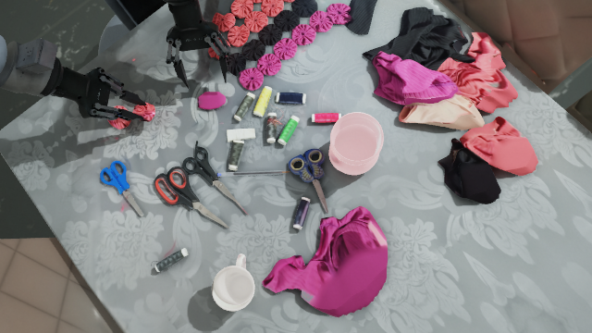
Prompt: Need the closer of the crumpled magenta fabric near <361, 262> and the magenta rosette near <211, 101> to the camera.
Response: The crumpled magenta fabric is nearer the lens.

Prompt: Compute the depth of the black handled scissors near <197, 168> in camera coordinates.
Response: Close to 84.5 centimeters.

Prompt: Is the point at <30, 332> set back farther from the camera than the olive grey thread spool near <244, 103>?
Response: Nope.

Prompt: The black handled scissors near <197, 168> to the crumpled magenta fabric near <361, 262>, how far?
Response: roughly 36.0 centimeters

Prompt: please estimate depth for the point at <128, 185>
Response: Maybe 85.0 centimeters.

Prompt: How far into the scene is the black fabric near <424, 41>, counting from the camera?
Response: Its depth is about 85.9 centimeters.

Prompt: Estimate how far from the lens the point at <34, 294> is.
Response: Close to 72.7 centimeters.

